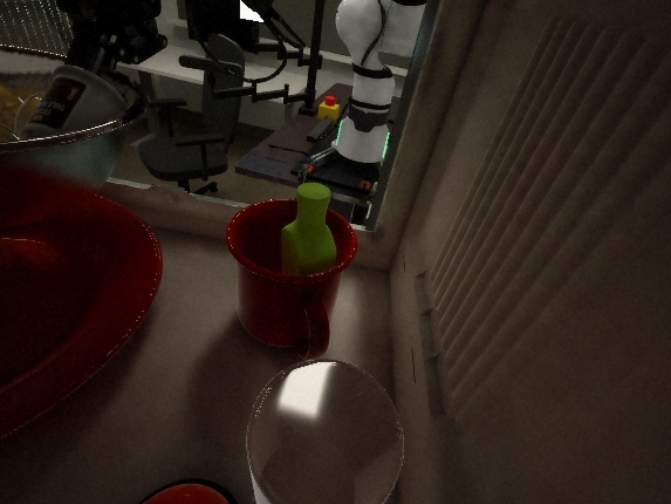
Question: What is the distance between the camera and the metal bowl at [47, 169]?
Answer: around 193 millimetres

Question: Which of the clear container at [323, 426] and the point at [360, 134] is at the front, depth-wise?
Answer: the clear container at [323, 426]

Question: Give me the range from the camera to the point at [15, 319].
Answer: around 234 millimetres

